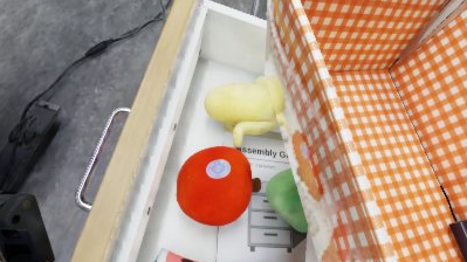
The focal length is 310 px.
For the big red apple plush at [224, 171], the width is 82 millimetres.
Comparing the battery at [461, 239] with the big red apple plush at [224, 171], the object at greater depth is the big red apple plush.
